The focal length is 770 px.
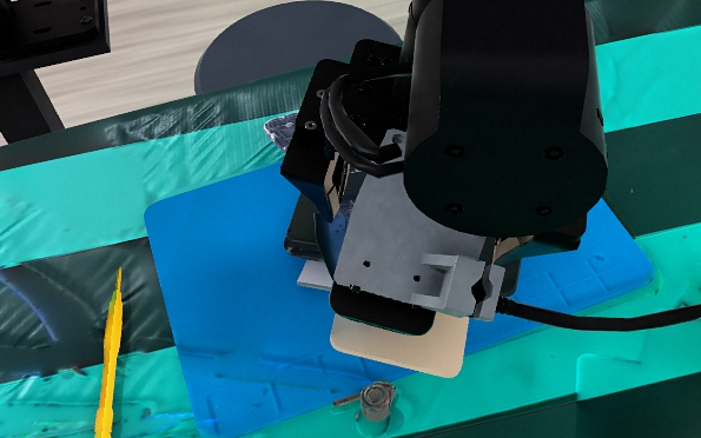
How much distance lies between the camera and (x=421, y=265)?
29.3cm

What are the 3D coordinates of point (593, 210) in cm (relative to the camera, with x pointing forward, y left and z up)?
(50.1, -16.0, 0.6)

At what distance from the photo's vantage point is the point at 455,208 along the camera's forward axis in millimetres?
227

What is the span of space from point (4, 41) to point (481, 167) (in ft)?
1.850

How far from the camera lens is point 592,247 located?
1.583 ft

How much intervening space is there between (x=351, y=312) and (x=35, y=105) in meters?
0.522

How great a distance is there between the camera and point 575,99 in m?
0.184

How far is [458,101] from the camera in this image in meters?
0.189

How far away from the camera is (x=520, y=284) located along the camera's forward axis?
471 millimetres

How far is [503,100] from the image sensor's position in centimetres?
18.7

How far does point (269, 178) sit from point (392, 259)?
268 millimetres

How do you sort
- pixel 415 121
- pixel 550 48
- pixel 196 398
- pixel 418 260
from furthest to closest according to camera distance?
pixel 196 398, pixel 418 260, pixel 415 121, pixel 550 48

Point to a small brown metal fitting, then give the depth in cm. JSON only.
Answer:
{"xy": [379, 392], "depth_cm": 42.1}

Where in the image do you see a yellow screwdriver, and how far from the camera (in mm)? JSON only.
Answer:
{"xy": [106, 429], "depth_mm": 432}

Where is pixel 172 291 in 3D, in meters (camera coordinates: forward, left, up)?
(0.492, 0.113, -0.046)

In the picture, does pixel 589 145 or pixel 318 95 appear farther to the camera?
pixel 318 95

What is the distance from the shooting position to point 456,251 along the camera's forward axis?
29.4cm

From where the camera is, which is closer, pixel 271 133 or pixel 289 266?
pixel 289 266

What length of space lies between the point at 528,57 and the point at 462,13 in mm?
22
